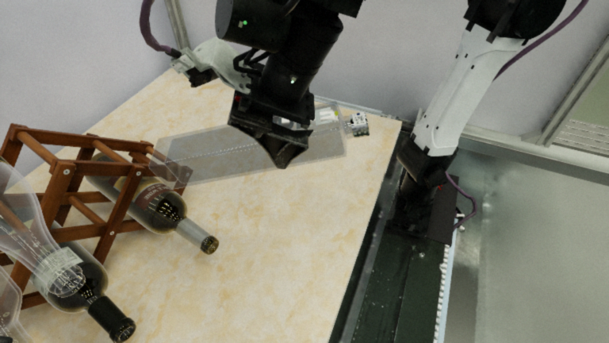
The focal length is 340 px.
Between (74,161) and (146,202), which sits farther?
(146,202)

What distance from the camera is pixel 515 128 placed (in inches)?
32.84

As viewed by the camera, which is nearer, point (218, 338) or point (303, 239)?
point (218, 338)

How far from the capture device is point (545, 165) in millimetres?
796

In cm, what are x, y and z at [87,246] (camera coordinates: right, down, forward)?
(-39.1, 13.5, 60.4)

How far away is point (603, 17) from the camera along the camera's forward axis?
0.623 m

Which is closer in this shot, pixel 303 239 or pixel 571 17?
pixel 571 17

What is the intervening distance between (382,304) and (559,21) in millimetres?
637

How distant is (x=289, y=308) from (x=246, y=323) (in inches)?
2.77

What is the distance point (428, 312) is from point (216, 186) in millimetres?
460

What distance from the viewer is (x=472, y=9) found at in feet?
1.443

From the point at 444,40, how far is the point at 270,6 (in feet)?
1.960

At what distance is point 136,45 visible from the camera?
898mm

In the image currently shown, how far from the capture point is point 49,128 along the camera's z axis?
0.745 meters

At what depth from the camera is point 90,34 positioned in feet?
2.535

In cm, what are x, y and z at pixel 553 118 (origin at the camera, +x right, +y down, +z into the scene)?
(55.9, -11.8, 75.3)

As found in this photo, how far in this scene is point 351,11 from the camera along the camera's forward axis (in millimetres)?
311

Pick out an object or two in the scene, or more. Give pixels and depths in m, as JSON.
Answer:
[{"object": "brown wooden wine rack", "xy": [59, 201], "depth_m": 0.431}, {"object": "large clear bottle", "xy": [59, 271], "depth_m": 0.332}]
